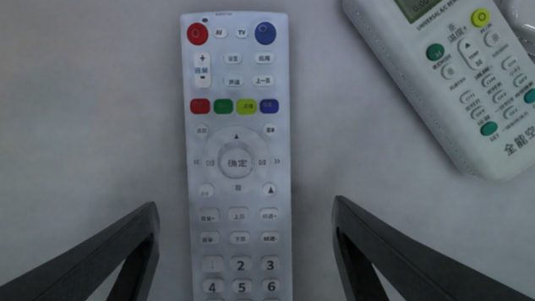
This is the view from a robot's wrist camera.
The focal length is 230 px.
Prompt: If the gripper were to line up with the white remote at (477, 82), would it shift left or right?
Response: Right

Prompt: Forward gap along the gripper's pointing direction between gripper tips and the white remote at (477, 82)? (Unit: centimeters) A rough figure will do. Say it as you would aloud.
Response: Three centimetres

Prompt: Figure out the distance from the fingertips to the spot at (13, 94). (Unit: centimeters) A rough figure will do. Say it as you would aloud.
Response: Fourteen centimetres

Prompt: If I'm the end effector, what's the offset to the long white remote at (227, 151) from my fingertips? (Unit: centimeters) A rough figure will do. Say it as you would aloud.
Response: Left one centimetre, then up two centimetres, then forward two centimetres

